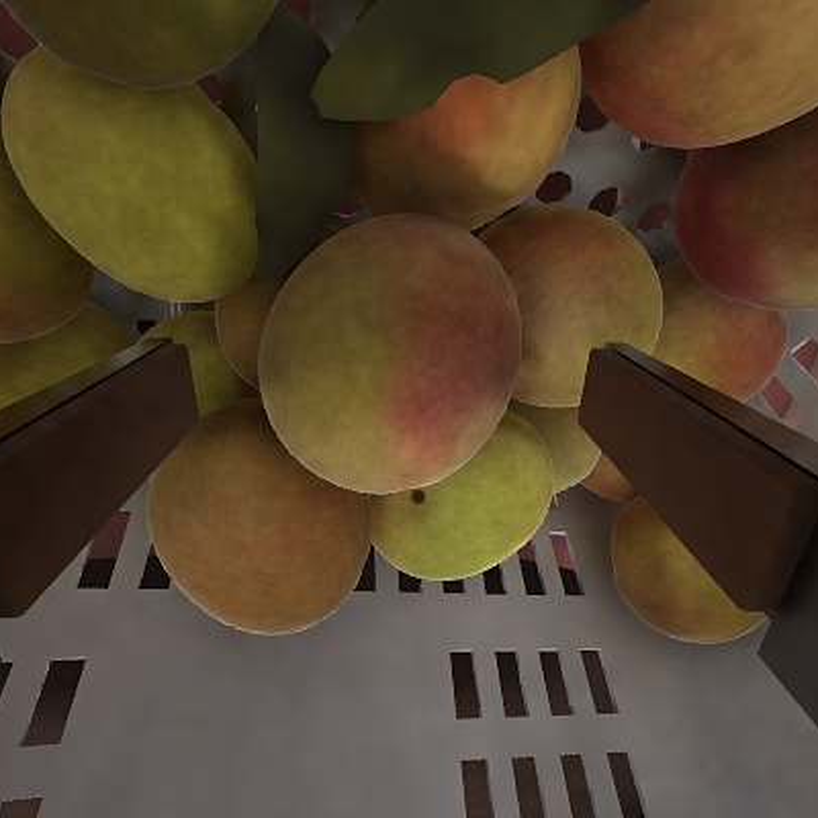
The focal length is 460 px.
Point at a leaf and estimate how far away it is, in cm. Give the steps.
Position in the image: (297, 125)
Edge pixels: (257, 142), (351, 144)
Span in pixels = √((351 − 257)² + (144 − 142)²) = 94 px
Actual span ≈ 1.8 cm
Distance from the camera = focal length × actual span / span in pixels = 460 × 1.8 / 94 = 8.8 cm
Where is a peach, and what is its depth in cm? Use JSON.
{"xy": [113, 195], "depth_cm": 8.4}
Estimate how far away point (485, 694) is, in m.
0.15
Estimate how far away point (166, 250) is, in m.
0.09
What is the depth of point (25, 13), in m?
0.07
